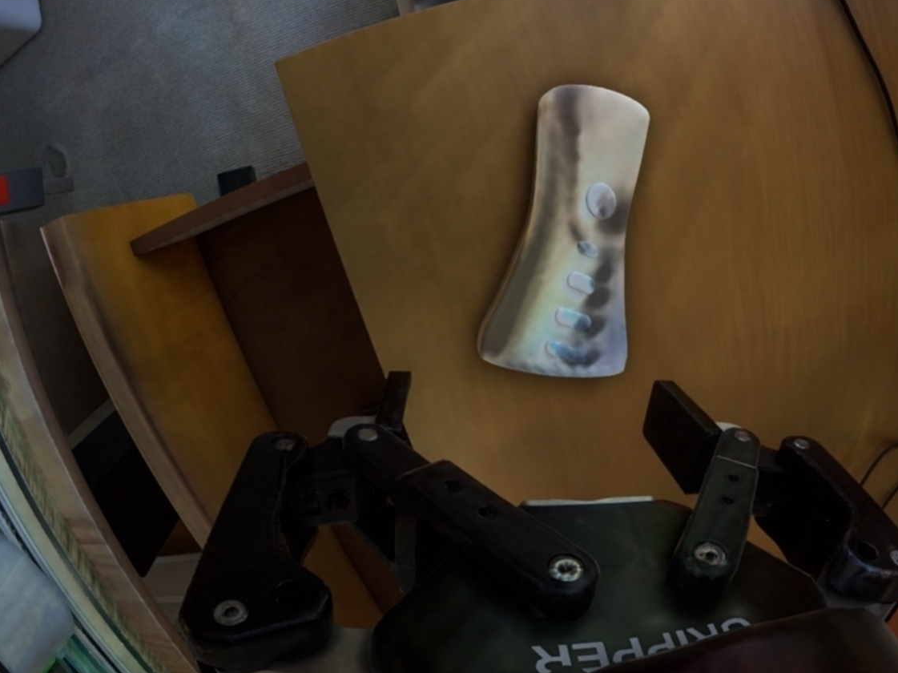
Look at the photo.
The end effector points straight at the white controller at (543, 296) after shifting 0.9 cm right and 2.5 cm up.
Taken left-right from the claw, the black cable at (847, 8) is located 18.8 cm right.
The distance from the fingertips to the surface at (469, 5) is 15.4 cm.
The TCP must translate sideways to align with the surface at (693, 130), by 8.2 cm right.
From the fingertips, the distance to the surface at (333, 292) comes to 29.7 cm.
The camera is separated from the black cable at (847, 8) by 15.2 cm.
